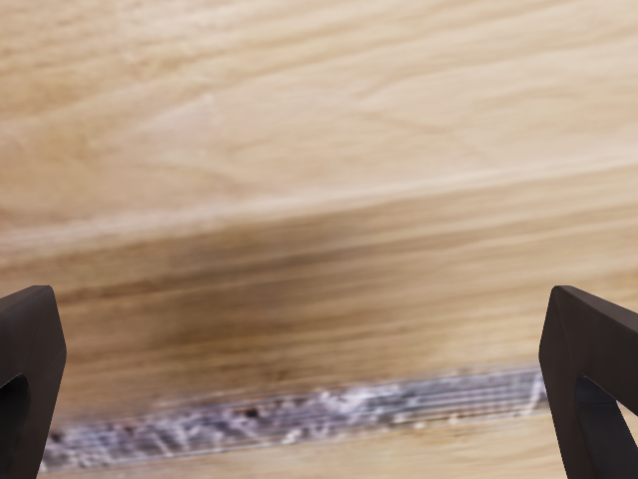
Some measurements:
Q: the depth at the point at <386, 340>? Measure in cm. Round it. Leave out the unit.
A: 21
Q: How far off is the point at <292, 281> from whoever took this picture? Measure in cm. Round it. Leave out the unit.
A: 20
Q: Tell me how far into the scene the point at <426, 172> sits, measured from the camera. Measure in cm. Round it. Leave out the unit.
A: 18
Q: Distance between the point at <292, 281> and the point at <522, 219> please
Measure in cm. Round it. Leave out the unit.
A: 7
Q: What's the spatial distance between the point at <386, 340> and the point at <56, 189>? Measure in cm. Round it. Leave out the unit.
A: 10
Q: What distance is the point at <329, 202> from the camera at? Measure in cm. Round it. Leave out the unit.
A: 19
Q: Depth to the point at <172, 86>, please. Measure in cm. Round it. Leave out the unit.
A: 17
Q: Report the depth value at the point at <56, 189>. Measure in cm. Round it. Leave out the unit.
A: 19
